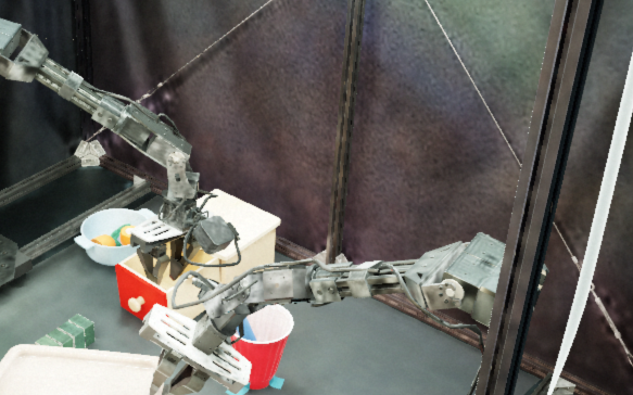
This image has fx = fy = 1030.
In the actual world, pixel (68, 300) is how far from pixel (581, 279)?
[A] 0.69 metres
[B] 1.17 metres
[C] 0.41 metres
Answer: B
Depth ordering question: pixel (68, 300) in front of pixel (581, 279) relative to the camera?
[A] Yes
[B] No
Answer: B
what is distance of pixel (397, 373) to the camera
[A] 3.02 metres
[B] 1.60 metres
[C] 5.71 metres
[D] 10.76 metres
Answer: B
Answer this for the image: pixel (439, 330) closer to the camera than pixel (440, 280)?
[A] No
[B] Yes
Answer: A
